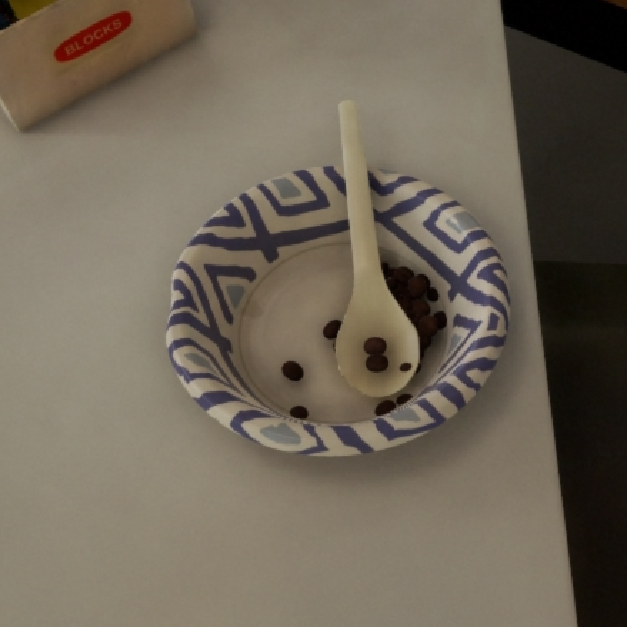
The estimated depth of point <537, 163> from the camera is 1374 mm.
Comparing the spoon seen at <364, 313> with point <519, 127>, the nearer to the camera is the spoon seen at <364, 313>.
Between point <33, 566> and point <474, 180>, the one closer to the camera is point <33, 566>.
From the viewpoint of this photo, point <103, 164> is 456 mm away.
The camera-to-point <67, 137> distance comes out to 471 mm.
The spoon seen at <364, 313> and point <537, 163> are 1104 mm apart.
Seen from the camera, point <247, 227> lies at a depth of 382 mm.
